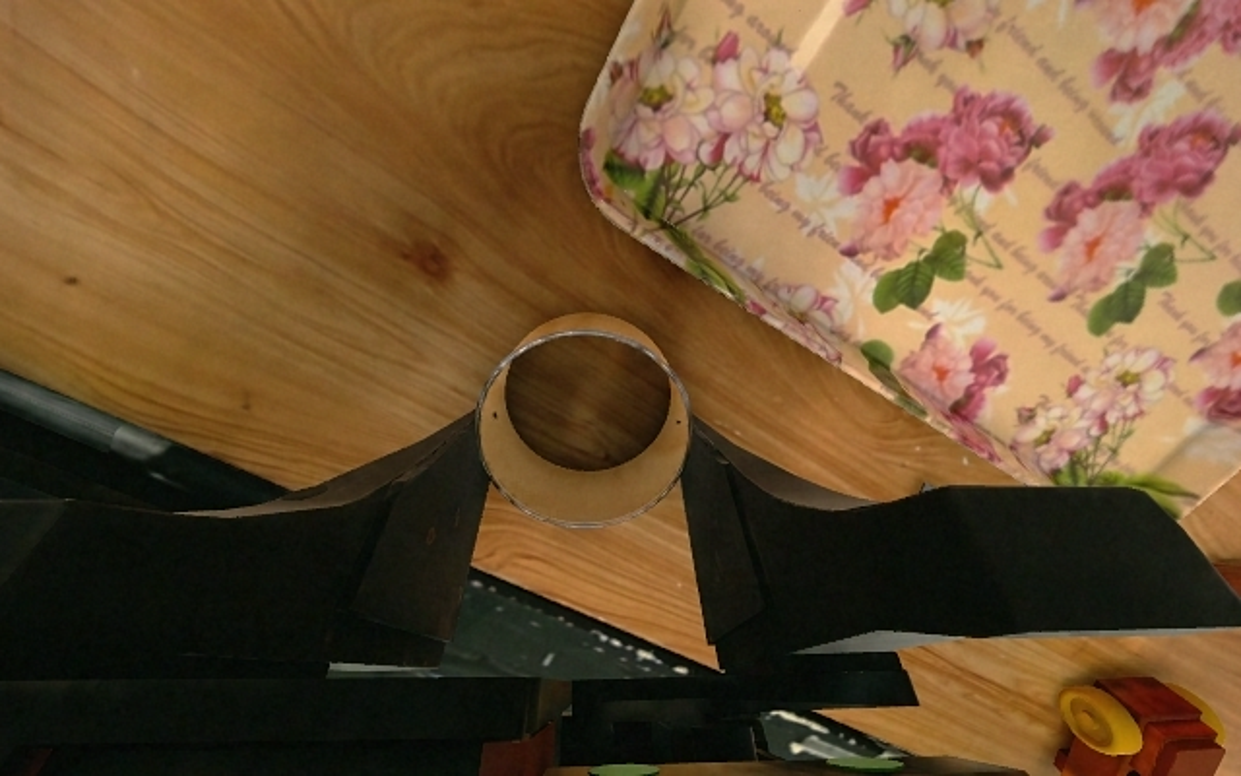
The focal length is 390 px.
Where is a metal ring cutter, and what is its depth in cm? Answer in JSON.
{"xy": [668, 454], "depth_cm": 14.7}
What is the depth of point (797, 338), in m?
0.14
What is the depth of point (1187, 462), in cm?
17.4
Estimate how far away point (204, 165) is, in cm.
12.8
